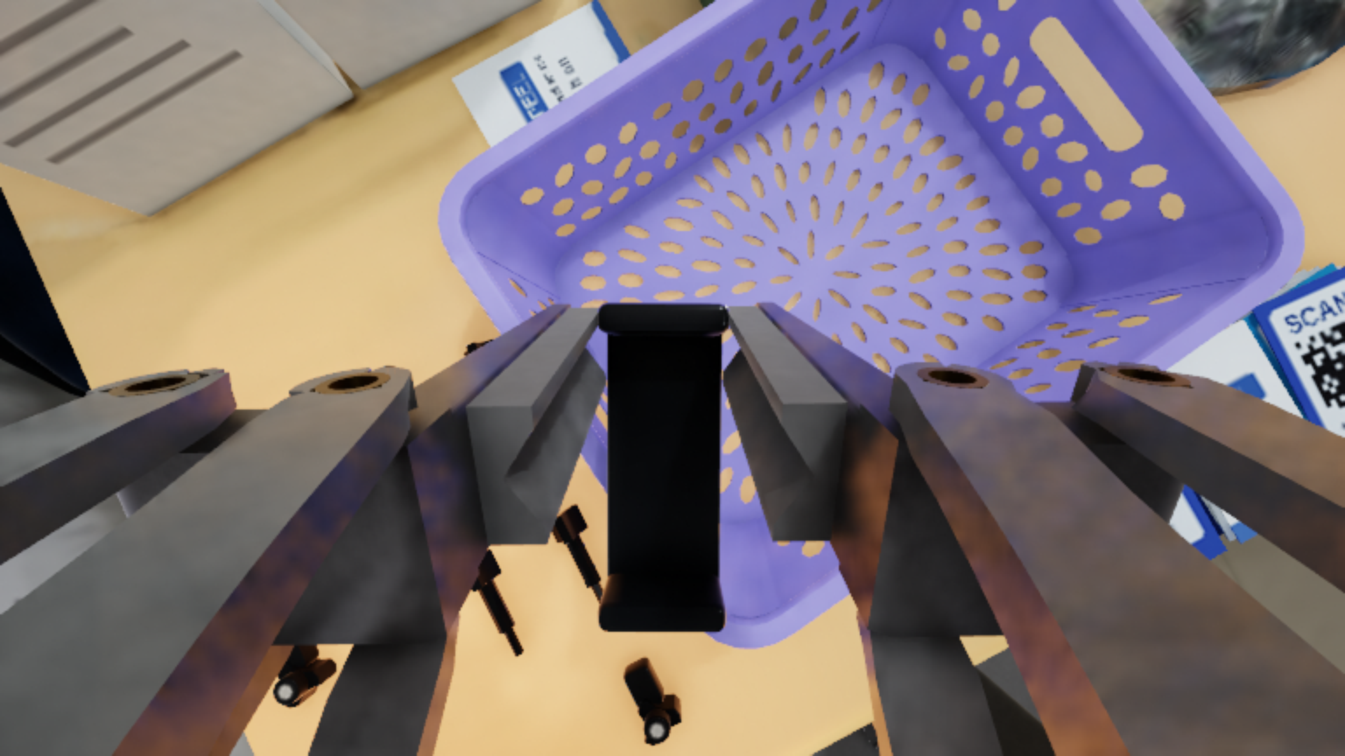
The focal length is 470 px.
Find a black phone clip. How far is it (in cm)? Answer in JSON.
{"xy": [668, 583], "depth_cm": 11.9}
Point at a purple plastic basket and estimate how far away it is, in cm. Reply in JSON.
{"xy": [1233, 254], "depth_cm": 16.4}
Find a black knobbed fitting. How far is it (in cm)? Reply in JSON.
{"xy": [655, 730], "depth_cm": 19.0}
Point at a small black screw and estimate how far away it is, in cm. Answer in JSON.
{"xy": [491, 601], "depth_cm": 20.1}
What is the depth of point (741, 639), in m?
0.145
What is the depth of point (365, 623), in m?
0.048
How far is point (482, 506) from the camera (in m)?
0.059
